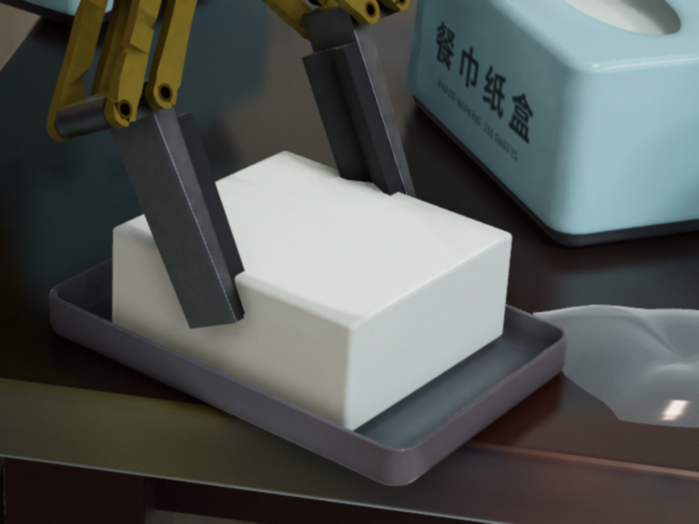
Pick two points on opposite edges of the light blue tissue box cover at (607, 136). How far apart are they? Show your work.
Real size ≈ 8.1 cm
Endpoints: (607, 23), (607, 230)
Apparent size = 230 − 23 = 207 px
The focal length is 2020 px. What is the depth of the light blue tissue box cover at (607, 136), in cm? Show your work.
Distance from the camera = focal length × real size ÷ apparent size = 2020 × 8.1 ÷ 207 = 79.0 cm
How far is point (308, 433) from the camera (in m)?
0.65
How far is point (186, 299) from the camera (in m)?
0.66
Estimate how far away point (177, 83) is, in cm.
63.2
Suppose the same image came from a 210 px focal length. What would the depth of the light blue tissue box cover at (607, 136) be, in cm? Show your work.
Distance from the camera = focal length × real size ÷ apparent size = 210 × 8.1 ÷ 207 = 8.2 cm
